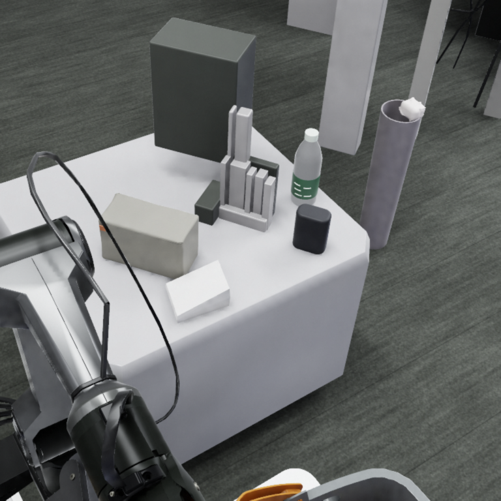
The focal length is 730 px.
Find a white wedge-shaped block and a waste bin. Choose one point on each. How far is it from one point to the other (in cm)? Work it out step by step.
White wedge-shaped block: at (201, 291), depth ≈ 145.1 cm
Waste bin: at (378, 213), depth ≈ 226.6 cm
Offset in the image plane ≈ 53.2 cm
Depth offset = 226.6 − 145.1 = 81.5 cm
Total distance = √(offset in the image plane² + depth offset²) = √(53.2² + 81.5²) = 97.3 cm
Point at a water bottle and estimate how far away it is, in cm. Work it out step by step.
Position in the image: (310, 173)
Edges: (293, 165), (320, 169)
Size in pixels = √((320 − 293)² + (169 − 165)²) = 27 px
True size ≈ 6.1 cm
Distance from the camera = focal length × true size / size in pixels = 730 × 6.1 / 27 = 164.9 cm
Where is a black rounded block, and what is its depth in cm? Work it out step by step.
Position in the image: (319, 222)
Edges: (294, 226), (328, 231)
Size in pixels = √((328 − 294)² + (231 − 226)²) = 34 px
True size ≈ 7.4 cm
Distance from the camera = focal length × true size / size in pixels = 730 × 7.4 / 34 = 158.9 cm
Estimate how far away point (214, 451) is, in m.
1.83
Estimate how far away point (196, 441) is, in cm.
168.7
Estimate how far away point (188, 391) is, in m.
1.53
